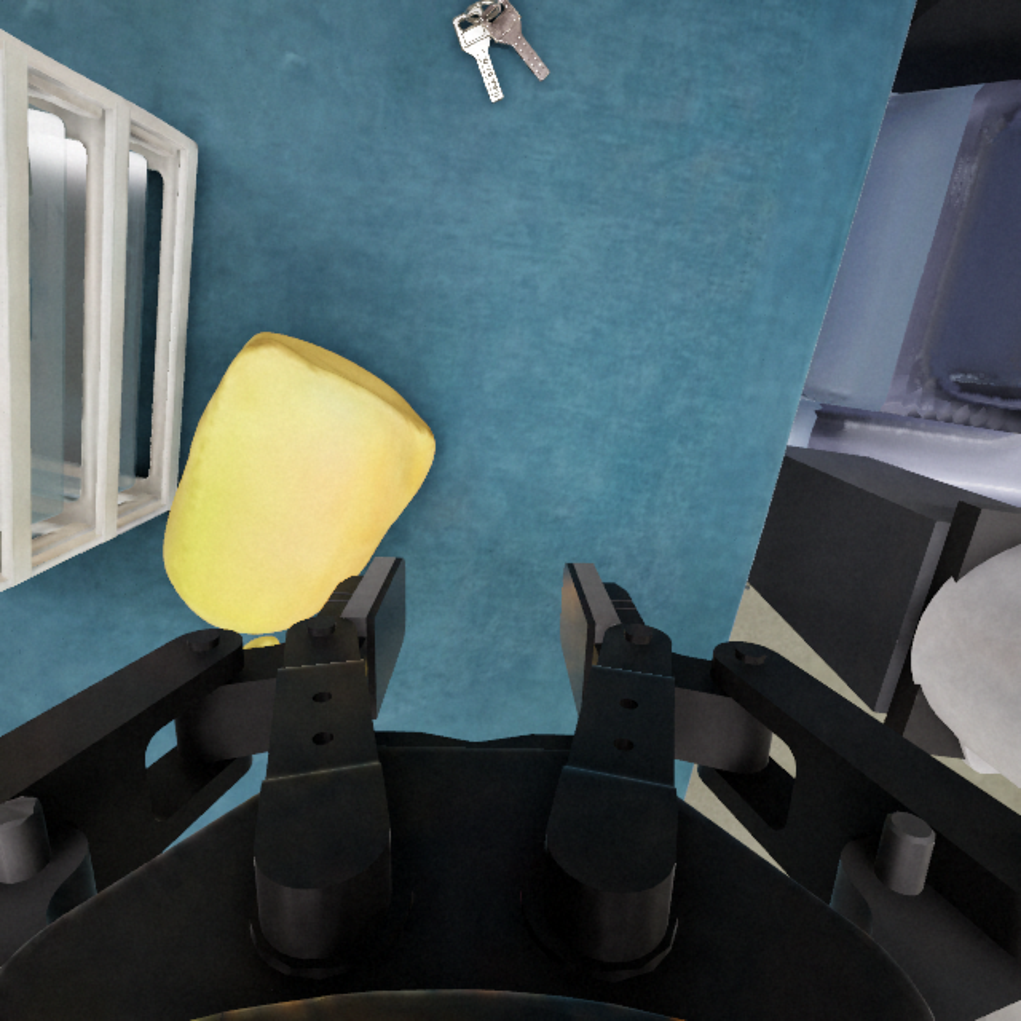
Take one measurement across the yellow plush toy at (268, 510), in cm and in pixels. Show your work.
Real size ≈ 15.6 cm
Edge pixels: (198, 615), (363, 368)
Apparent size = √((363 − 198)² + (615 − 368)²) = 297 px
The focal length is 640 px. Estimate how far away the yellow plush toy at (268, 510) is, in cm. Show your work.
Distance = focal length × real size / apparent size = 640 × 15.6 / 297 = 33.6 cm
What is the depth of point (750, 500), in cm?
40.1
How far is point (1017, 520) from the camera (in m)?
0.385
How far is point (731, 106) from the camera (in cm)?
34.3
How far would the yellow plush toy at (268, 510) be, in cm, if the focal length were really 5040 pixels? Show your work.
Distance = focal length × real size / apparent size = 5040 × 15.6 / 297 = 264.7 cm
